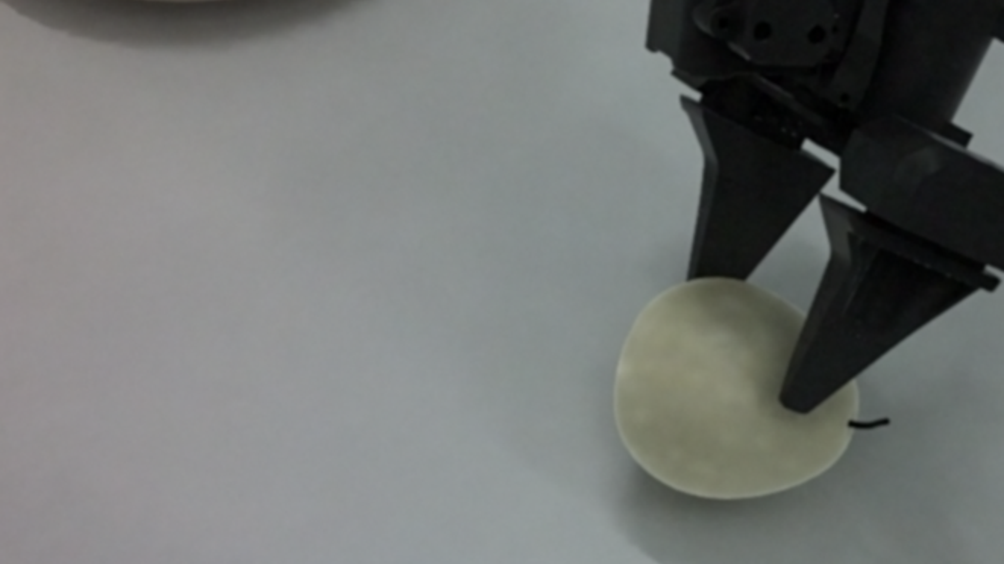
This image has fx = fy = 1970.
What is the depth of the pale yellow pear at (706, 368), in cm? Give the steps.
Physical size: about 7.9 cm
Opposite edges: (652, 301), (797, 483)
Size in pixels = sqrt((797 - 652)^2 + (483 - 301)^2) = 233 px
Depth = focal length * physical size / size in pixels = 1970 * 7.9 / 233 = 66.8 cm
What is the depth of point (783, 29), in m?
0.593
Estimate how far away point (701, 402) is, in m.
0.645
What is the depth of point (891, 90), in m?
0.633
